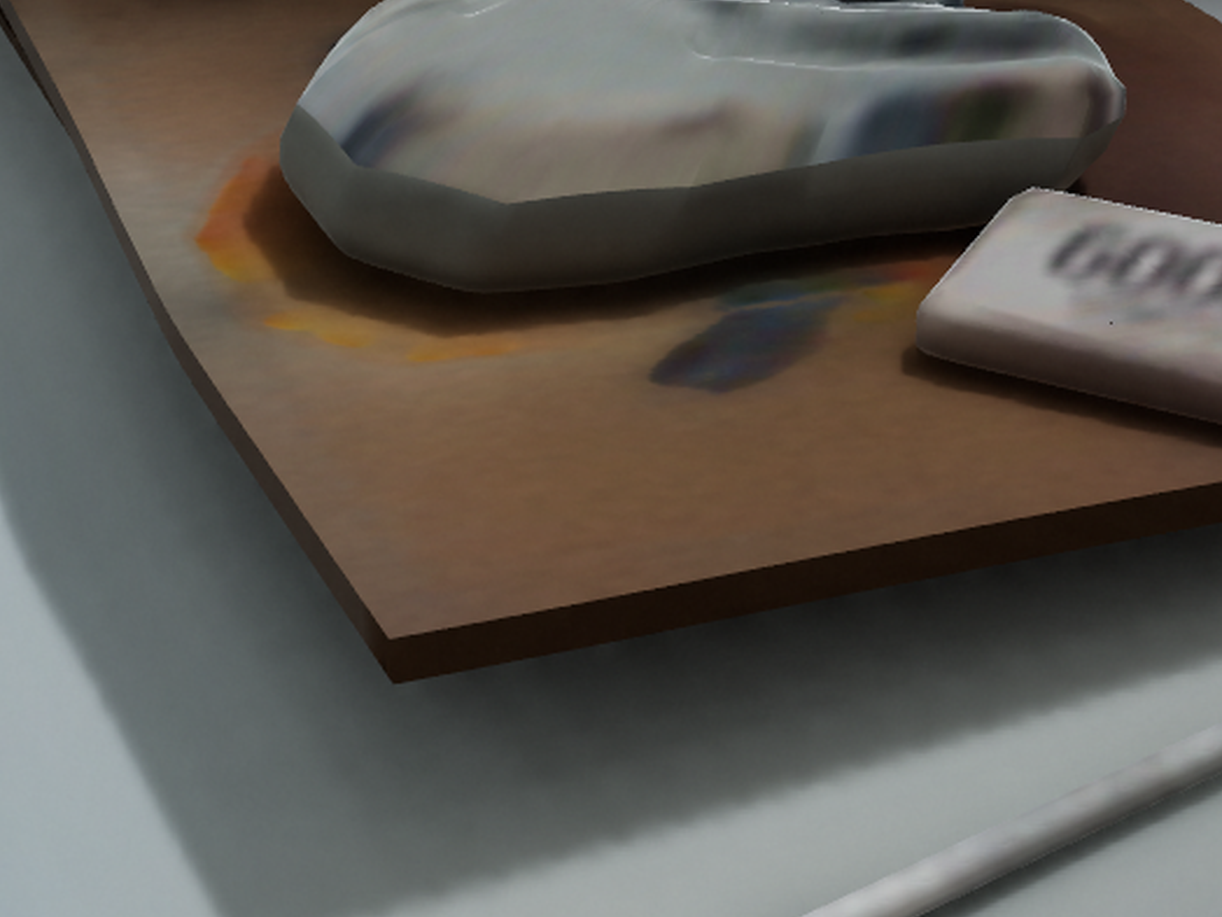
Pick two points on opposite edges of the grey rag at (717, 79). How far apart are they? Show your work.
Actual span ≈ 11.5 cm
Edges: (279, 148), (1074, 24)
Span in pixels = √((1074 − 279)² + (148 − 24)²) = 805 px
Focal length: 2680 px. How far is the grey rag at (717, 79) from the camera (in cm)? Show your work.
Distance = focal length × actual span / span in pixels = 2680 × 11.5 / 805 = 38.3 cm
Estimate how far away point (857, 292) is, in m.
0.35
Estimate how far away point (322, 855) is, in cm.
27.6
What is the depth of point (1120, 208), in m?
0.36
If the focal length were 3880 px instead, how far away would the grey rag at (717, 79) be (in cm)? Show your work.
Distance = focal length × actual span / span in pixels = 3880 × 11.5 / 805 = 55.4 cm
